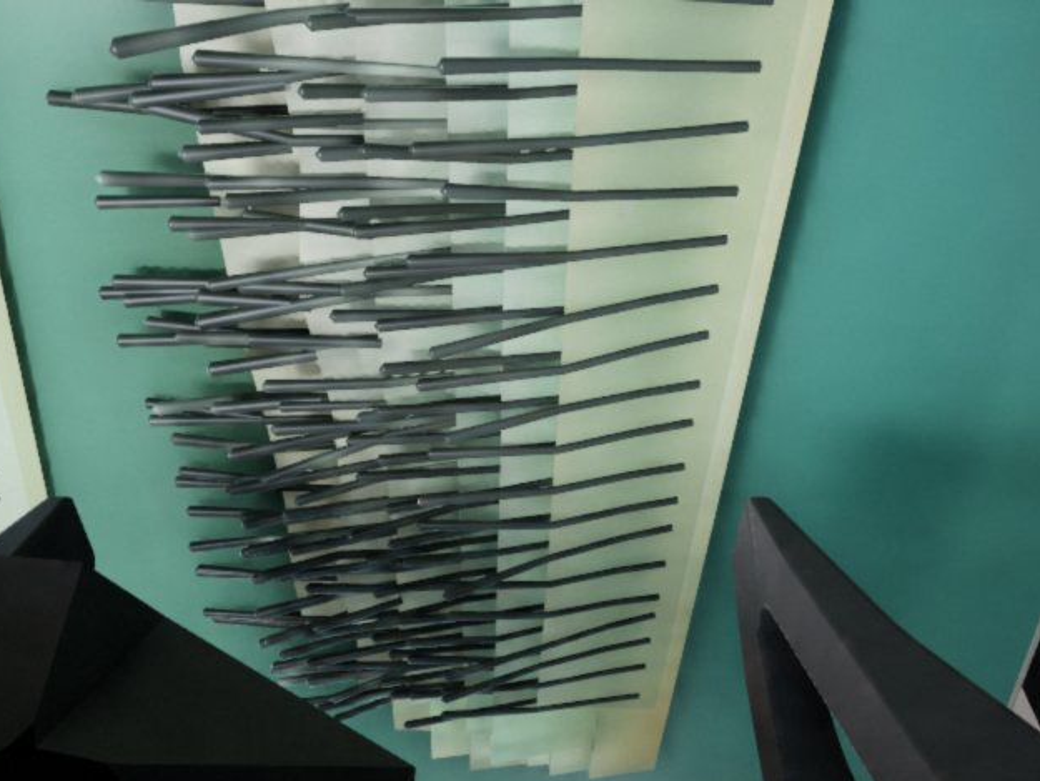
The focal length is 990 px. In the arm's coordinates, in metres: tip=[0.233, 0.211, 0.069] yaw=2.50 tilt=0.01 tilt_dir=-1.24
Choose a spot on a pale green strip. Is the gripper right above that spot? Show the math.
Pale green strip: at (678, 142)
Going straight down, the gripper lands at: (421, 413)
Error right in the image ≈ 0.035 m
Error up in the image ≈ 0.049 m
Image right, in the arm's axes = (cos(yaw), sin(yaw)) = (cos(2.50), sin(2.50)) = (-0.801, 0.598)
Image up, in the arm's axes = (-sin(yaw), cos(yaw)) = (-0.598, -0.801)
Move = error right × image right + error up × image up = 0.035 × (-0.801, 0.598) + 0.049 × (-0.598, -0.801) = (-0.057, -0.018) m
Goal = tip + move = (0.233, 0.211) + (-0.057, -0.018) = (0.176, 0.193) m
Distance to move = √((-0.057)² + (-0.018)²) = 0.060 m
Lined up (within 0.02 m)? 0.060 ≥ 0.02, so no
